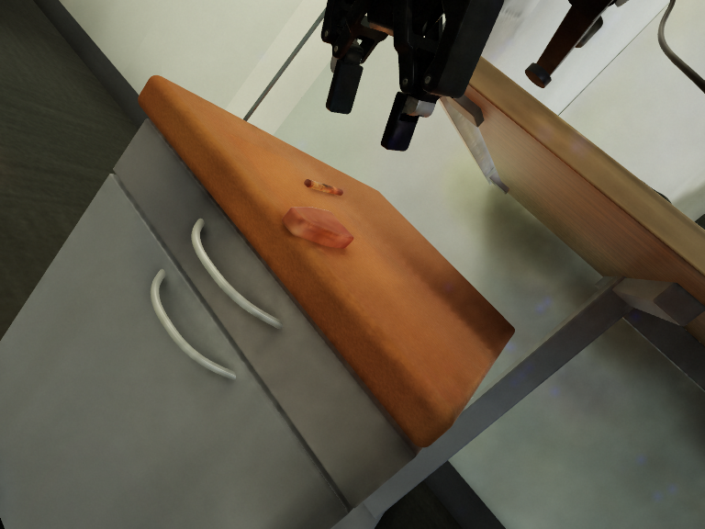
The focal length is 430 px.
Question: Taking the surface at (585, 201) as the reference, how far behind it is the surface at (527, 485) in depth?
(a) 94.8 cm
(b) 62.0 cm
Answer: b

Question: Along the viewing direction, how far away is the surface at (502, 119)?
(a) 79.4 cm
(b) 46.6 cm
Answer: b

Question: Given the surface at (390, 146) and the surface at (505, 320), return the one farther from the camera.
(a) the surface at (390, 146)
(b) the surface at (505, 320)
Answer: b

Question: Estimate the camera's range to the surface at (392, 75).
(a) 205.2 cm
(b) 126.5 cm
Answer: b

